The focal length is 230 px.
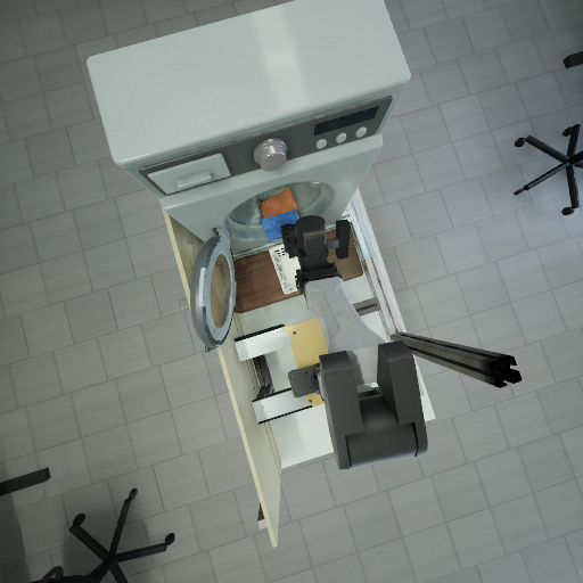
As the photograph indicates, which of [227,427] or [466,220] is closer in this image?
[227,427]

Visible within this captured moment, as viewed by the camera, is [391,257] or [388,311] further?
[391,257]

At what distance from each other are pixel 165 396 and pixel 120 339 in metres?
0.496

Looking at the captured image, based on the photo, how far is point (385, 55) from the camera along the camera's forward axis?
0.941 feet

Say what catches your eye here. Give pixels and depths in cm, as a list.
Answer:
- blue cloth [288, 218]: 62.3 cm
- washing machine dial [268, 157]: 31.8 cm
- washing machine door [222, 284]: 53.7 cm
- orange cloth [287, 198]: 62.6 cm
- washing machine soap drawer [199, 174]: 32.7 cm

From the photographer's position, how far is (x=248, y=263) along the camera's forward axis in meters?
0.751

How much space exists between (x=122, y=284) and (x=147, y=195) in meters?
0.650

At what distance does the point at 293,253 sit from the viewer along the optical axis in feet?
1.887

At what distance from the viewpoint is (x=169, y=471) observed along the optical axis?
1.529m

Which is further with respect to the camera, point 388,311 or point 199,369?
point 199,369

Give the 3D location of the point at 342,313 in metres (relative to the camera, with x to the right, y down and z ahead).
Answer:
(0.066, 0.029, 0.306)

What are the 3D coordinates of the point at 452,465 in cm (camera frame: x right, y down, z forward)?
(106.9, 115.2, 154.6)

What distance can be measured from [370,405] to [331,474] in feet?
5.549

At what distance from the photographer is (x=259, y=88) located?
28.3 centimetres

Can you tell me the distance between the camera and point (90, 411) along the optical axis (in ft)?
5.090

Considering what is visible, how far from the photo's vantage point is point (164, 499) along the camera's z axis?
1.518m

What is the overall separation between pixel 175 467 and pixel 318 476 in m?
0.938

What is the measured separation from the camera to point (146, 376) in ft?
5.150
